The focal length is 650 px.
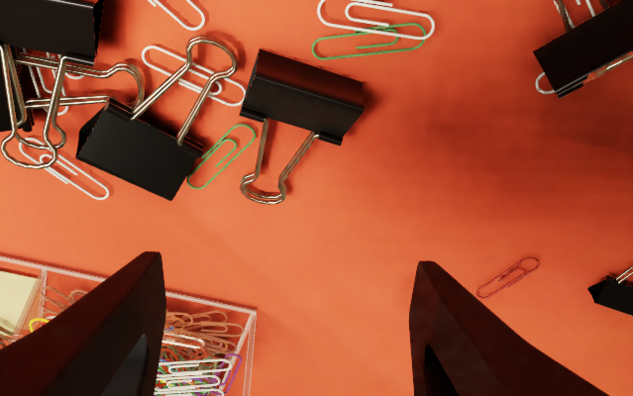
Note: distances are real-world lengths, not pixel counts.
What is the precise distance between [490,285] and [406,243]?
41 millimetres

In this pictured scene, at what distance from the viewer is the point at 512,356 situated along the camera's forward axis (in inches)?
3.06

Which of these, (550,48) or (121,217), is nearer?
(550,48)

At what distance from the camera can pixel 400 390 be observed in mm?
291

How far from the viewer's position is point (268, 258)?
0.775ft

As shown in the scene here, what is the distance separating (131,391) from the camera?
4.00 inches

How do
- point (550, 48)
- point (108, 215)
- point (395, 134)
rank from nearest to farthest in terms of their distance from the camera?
1. point (550, 48)
2. point (395, 134)
3. point (108, 215)

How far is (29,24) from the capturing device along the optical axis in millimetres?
162

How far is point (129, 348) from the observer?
0.309 ft

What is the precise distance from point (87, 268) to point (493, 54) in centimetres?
16.0

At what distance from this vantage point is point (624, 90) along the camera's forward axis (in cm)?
19.1

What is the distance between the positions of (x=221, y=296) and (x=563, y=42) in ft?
0.494

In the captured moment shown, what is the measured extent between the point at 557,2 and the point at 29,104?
147 millimetres

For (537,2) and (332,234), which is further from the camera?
(332,234)

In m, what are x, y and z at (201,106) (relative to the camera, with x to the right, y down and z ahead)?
(-0.034, -0.027, 0.194)

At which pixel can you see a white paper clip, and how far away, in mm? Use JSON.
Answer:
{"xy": [50, 169], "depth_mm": 207}

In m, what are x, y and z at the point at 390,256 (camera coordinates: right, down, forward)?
(0.027, 0.021, 0.236)

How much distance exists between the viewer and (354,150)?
0.205m

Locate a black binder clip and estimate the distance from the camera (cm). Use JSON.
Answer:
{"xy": [78, 46], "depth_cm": 16.8}

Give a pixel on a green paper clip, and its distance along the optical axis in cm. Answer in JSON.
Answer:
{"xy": [219, 143], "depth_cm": 20.0}
